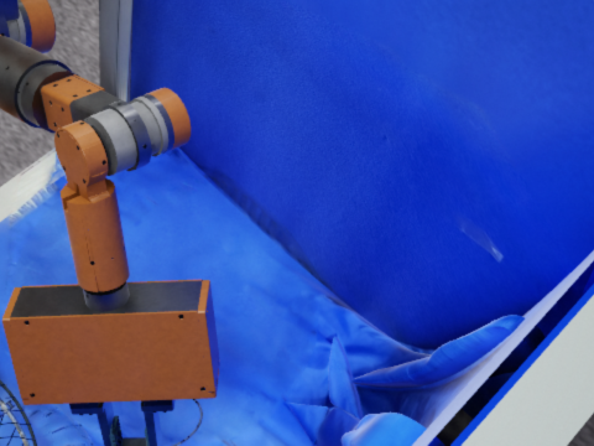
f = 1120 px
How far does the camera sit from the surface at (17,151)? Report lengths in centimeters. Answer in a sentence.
The picture puts the surface at (17,151) at a depth of 209.5 centimeters.
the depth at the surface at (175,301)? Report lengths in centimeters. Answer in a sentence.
The surface at (175,301) appears at a camera distance of 87.2 centimeters.
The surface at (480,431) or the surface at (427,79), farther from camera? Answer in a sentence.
As for the surface at (480,431) and the surface at (427,79), the farther away is the surface at (427,79).
